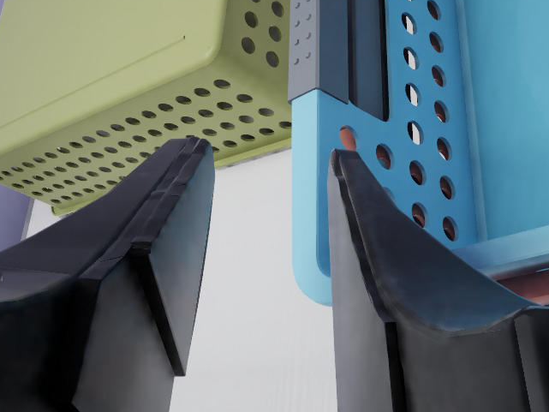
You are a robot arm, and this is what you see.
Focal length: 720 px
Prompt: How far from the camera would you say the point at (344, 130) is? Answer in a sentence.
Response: Its depth is about 22.5 centimetres.

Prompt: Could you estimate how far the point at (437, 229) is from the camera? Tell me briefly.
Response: 22.9 centimetres, roughly.

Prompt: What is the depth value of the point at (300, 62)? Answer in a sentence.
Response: The depth is 21.5 centimetres.

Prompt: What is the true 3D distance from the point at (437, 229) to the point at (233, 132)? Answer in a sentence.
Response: The distance is about 19.2 centimetres.

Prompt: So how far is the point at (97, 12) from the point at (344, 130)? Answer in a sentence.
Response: I'd say 26.0 centimetres.

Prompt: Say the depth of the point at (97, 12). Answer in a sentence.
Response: I'd say 43.1 centimetres.

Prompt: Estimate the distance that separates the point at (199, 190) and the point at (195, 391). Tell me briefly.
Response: Around 28.0 centimetres.

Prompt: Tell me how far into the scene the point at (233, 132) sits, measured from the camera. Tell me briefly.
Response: Depth: 39.9 centimetres.

